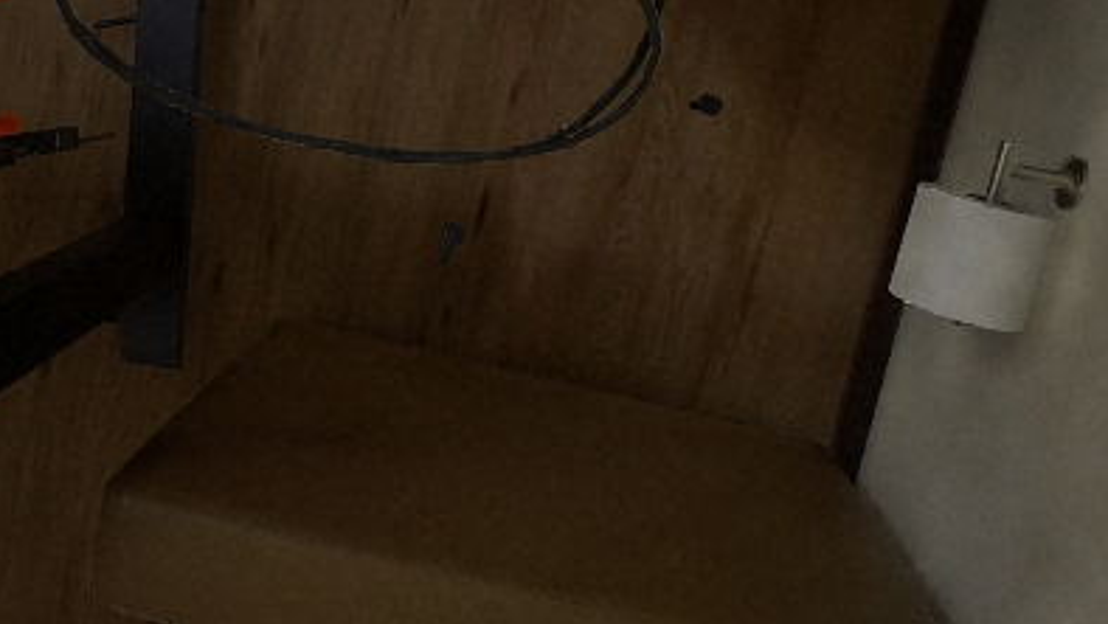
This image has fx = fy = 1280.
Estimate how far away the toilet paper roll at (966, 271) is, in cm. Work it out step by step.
Physical size ≈ 10.6 cm
Edge pixels: (953, 320), (987, 202)
Apparent size = sqrt((987 - 953)^2 + (320 - 202)^2) = 123 px
Depth = focal length * physical size / apparent size = 1280 * 10.6 / 123 = 110.3 cm
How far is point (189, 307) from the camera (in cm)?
171.4
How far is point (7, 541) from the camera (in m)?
1.777
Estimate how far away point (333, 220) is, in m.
1.683
